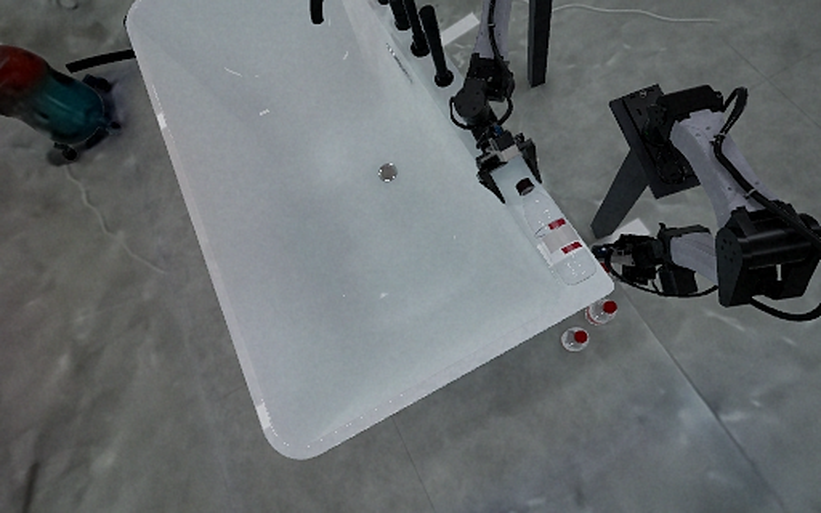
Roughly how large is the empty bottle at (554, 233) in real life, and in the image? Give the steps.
Actual span: about 22.2 cm
Endpoints: (522, 179), (583, 280)
Apparent span = sqrt((583 - 522)^2 + (280 - 179)^2) = 118 px
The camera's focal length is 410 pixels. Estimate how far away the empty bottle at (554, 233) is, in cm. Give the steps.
Depth = focal length * actual span / apparent span = 410 * 22.2 / 118 = 77.1 cm
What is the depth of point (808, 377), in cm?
109.6
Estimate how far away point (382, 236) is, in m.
1.413
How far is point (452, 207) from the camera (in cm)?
132.9
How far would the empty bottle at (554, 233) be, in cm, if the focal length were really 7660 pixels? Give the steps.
Depth = focal length * actual span / apparent span = 7660 * 22.2 / 118 = 1441.1 cm
